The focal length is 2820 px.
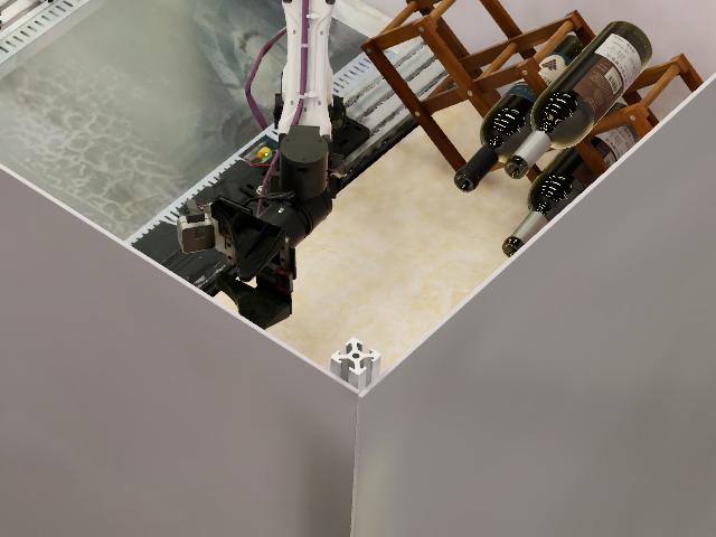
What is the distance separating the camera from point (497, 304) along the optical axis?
2.384 meters

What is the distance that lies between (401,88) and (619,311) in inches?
43.21

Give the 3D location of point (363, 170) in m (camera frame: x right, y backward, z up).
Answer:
(0.007, -3.805, 0.132)

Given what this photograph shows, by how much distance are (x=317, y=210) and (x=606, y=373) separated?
0.757 m

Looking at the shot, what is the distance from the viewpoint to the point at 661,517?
3011 mm

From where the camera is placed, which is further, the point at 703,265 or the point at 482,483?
the point at 703,265

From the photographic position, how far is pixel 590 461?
108.26 inches

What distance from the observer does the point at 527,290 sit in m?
2.422

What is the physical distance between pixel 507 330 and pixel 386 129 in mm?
1375

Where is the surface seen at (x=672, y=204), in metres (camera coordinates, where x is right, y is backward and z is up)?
(0.291, -2.604, 0.059)

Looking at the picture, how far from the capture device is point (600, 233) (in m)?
2.494

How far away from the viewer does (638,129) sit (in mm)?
3475

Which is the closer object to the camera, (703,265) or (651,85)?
(703,265)

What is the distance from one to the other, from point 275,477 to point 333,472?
81 mm

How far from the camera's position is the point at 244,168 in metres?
3.713

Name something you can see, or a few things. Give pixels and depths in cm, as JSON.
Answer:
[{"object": "brown wooden wine rack", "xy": [499, 54], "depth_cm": 369.5}, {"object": "dark green wine bottle", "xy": [572, 104], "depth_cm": 344.3}]

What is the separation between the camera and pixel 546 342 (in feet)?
8.247

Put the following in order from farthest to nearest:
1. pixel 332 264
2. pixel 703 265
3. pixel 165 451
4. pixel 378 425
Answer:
1. pixel 332 264
2. pixel 703 265
3. pixel 165 451
4. pixel 378 425
